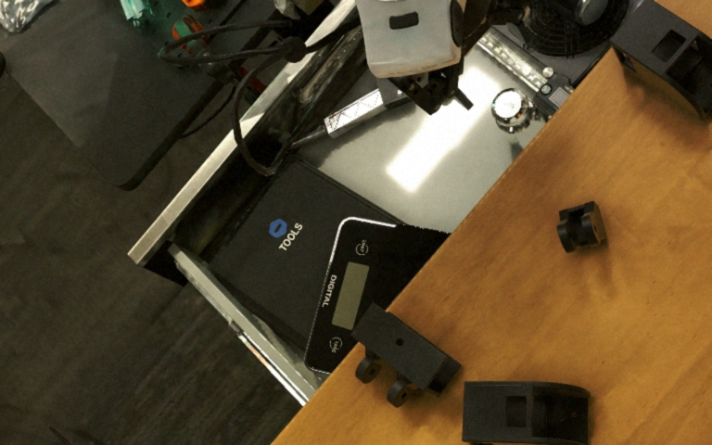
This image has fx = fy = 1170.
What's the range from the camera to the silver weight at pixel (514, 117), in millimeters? 1044 millimetres
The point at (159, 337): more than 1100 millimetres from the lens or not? yes
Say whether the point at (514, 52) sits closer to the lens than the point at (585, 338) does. no
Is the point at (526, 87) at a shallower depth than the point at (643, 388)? no
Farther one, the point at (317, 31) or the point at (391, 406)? the point at (317, 31)
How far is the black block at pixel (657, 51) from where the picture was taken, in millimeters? 907 millimetres
